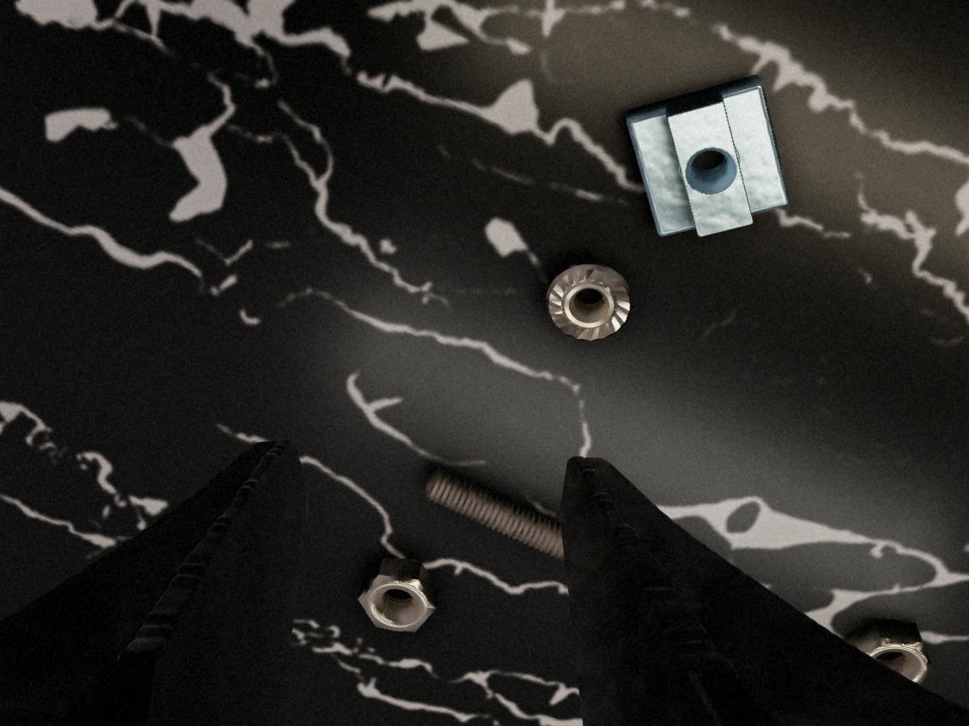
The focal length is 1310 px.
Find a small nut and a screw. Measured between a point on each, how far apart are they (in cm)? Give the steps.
Small nut: at (410, 614), depth ~ 23.7 cm
Screw: at (477, 505), depth ~ 22.3 cm
Difference in the image plane ~ 2.5 cm
Depth difference = 23.7 - 22.3 = 1.4 cm
Straight-line distance = sqrt(difference in the image plane**2 + depth difference**2) = sqrt(2.5**2 + 1.4**2) = 2.9 cm
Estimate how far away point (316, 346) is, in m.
0.218
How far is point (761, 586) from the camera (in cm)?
10.0
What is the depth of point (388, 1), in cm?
18.9
